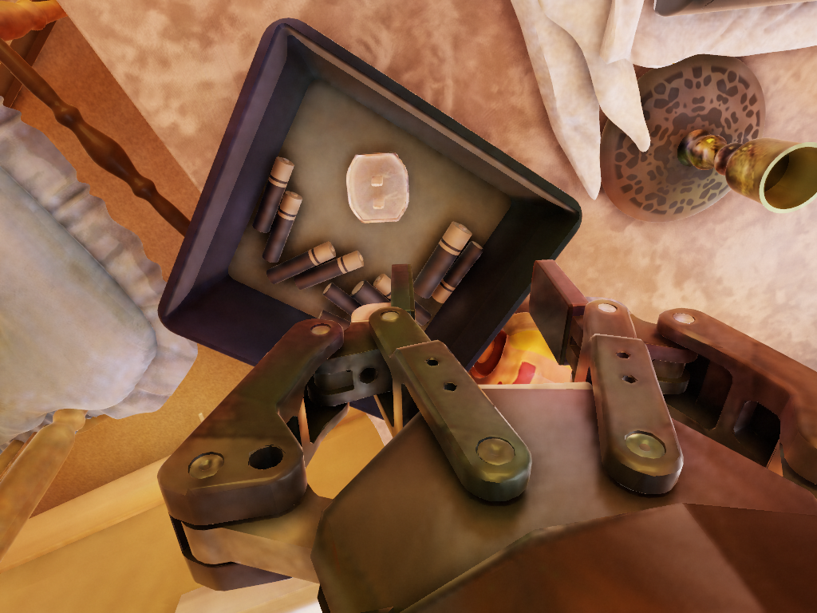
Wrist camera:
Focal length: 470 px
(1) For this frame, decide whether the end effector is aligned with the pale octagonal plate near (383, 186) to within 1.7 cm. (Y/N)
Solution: N
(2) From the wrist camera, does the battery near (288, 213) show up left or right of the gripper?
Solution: Left
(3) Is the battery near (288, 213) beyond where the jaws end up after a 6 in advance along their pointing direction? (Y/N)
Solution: N
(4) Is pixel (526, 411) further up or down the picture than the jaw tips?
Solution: Down
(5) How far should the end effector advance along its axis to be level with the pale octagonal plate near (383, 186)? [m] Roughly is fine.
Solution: 0.12 m
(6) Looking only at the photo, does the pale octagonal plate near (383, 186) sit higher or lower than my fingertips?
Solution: Higher
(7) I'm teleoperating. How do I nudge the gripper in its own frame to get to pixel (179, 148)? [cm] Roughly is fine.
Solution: 15 cm left, 3 cm up, 12 cm forward
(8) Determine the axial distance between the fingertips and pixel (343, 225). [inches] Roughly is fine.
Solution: 5 in
